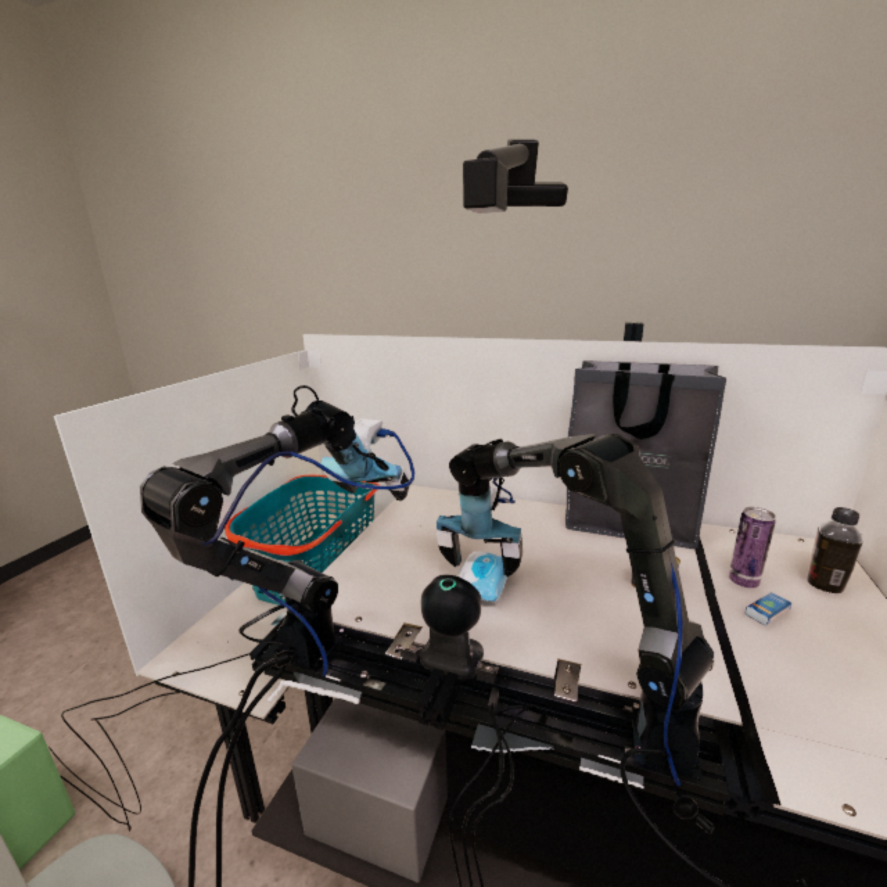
[INFO] longest side of the slim purple drink can at 760,531 (inches): 6
[INFO] 3D dist the teal basket at 343,524 to the blue box at 765,606 (inches): 35
[INFO] the slim purple drink can at 760,531 ↔ the round black gadget at 451,621 distance (inches): 25
[INFO] more distant: the teal basket at 343,524 or the round black gadget: teal basket
